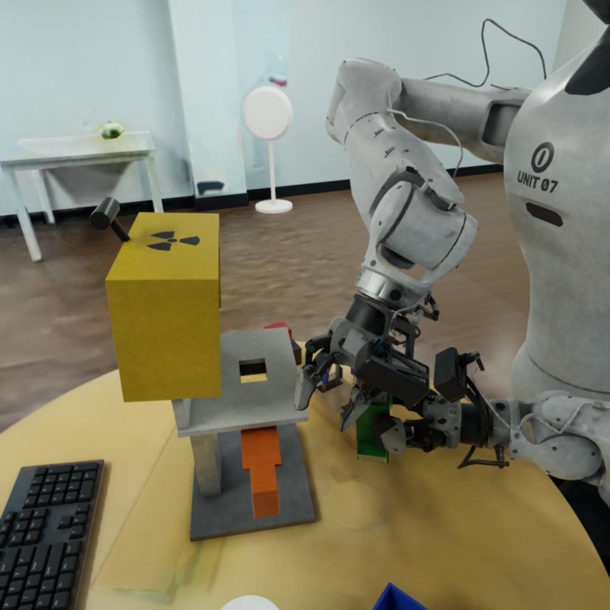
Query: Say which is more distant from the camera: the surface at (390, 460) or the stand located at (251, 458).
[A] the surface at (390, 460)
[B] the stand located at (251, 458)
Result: [A] the surface at (390, 460)
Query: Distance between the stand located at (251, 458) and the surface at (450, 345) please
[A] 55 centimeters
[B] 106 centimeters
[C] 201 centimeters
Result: [C] 201 centimeters
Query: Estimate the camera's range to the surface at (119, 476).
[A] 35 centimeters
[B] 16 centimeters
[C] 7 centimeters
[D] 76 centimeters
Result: [D] 76 centimeters
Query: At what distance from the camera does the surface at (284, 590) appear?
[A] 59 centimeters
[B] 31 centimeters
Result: [A] 59 centimeters
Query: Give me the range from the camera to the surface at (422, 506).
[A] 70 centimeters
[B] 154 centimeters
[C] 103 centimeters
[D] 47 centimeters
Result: [A] 70 centimeters
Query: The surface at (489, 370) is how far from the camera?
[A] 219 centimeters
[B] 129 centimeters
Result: [A] 219 centimeters
